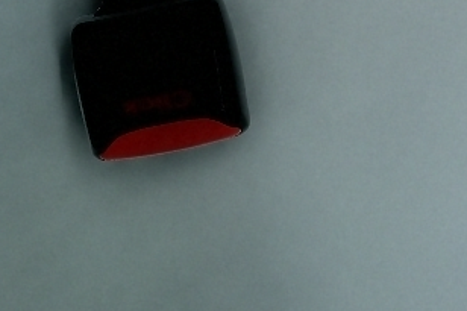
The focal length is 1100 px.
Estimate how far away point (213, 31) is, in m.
0.33
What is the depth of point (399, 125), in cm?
36.3
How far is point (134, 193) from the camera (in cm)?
37.8
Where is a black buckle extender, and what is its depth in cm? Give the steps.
Pixel: (134, 50)
Edge pixels: (74, 72), (236, 41)
Size in pixels = √((236 - 74)² + (72 - 41)²) = 165 px
True size ≈ 5.0 cm
Depth = focal length · true size / size in pixels = 1100 · 5.0 / 165 = 33.3 cm
